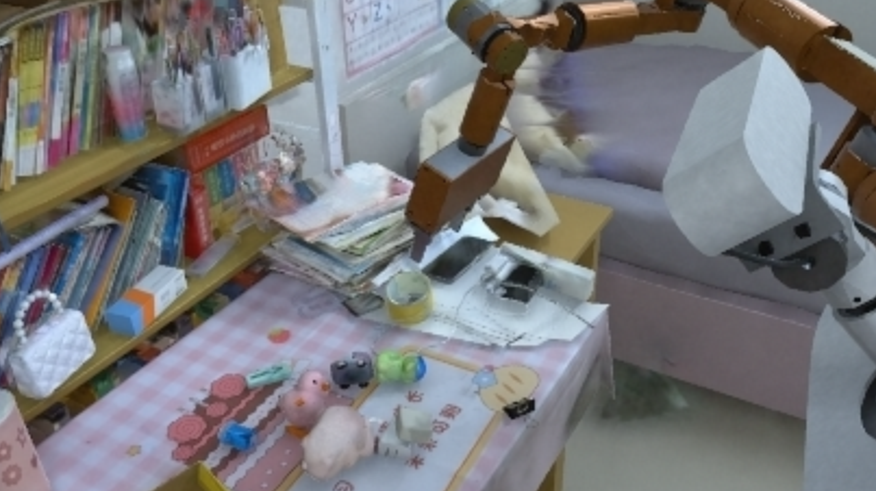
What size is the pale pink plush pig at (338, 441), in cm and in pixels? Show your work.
Actual size: about 9.5 cm
Edges: (325, 479), (350, 408)
Size in pixels = sqrt((350 - 325)^2 + (479 - 408)^2) = 75 px
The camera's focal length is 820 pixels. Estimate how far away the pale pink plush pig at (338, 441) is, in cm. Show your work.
Depth = focal length * actual size / size in pixels = 820 * 9.5 / 75 = 103.9 cm
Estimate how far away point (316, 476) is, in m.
1.048
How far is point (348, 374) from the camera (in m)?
1.220
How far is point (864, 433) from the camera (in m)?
0.433
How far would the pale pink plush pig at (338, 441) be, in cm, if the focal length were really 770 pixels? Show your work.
Depth = focal length * actual size / size in pixels = 770 * 9.5 / 75 = 97.5 cm
